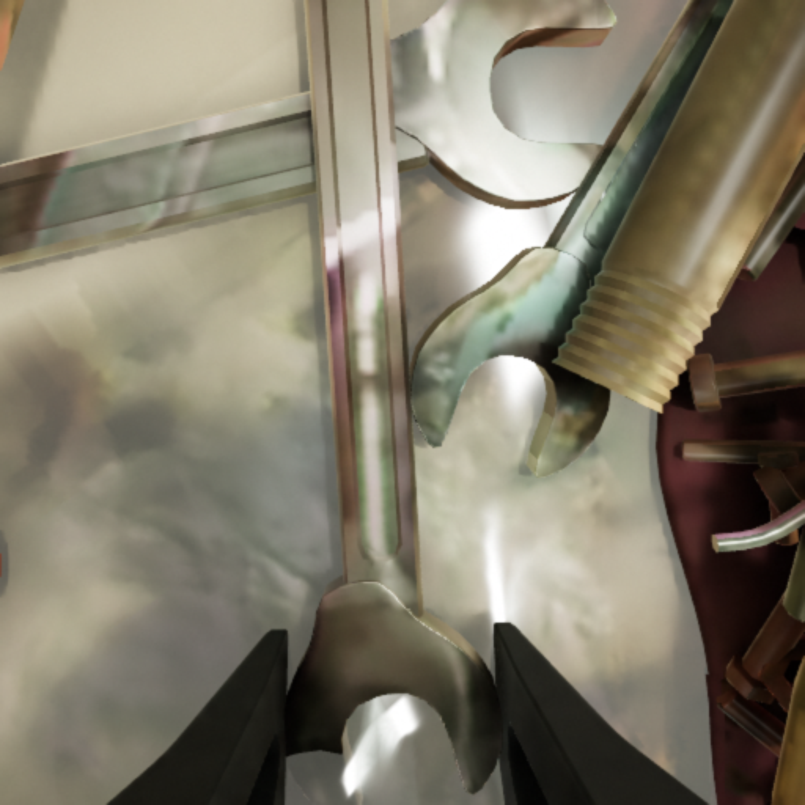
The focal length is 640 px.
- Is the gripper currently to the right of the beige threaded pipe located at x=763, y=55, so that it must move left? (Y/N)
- N
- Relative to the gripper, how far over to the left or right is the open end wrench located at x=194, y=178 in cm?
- Left: 2.9 centimeters
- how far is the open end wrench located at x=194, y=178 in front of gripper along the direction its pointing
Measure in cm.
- 2.4 centimeters
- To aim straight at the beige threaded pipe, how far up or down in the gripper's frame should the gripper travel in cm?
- Up: 8.7 centimeters
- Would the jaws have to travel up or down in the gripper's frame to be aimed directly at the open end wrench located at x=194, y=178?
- Up
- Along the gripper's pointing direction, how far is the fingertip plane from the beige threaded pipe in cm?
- 0.6 centimeters
